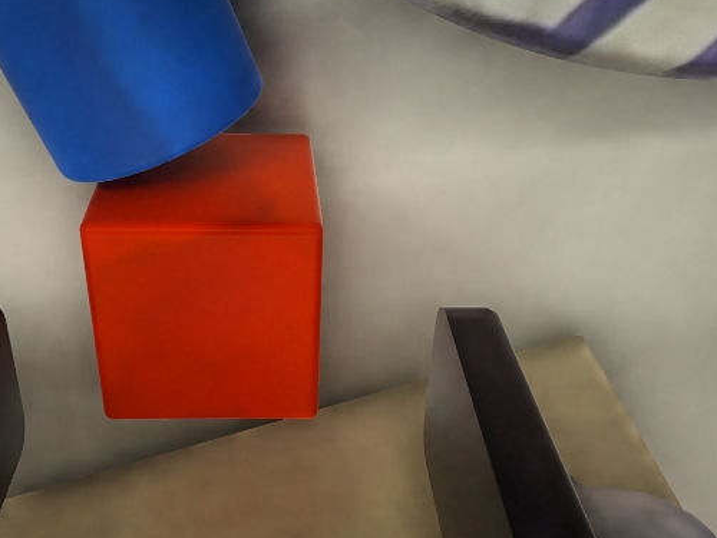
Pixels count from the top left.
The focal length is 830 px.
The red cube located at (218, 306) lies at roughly 0.101 m from the camera.
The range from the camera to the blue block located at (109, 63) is 0.086 m.
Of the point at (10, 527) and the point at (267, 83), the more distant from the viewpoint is the point at (10, 527).
